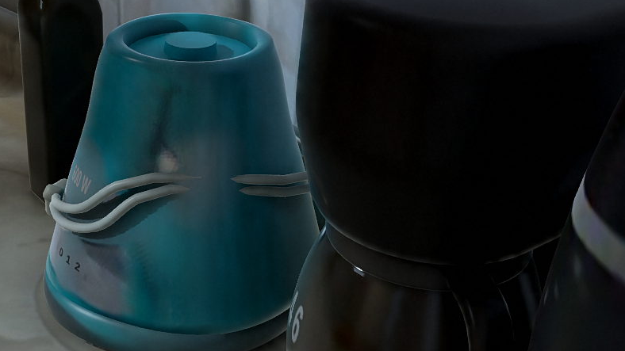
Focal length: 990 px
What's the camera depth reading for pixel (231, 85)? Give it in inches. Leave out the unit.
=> 21.2
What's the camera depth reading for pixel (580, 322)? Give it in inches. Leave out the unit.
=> 11.6
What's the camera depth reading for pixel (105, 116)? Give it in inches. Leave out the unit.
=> 21.8
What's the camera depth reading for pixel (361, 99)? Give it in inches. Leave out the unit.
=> 14.8
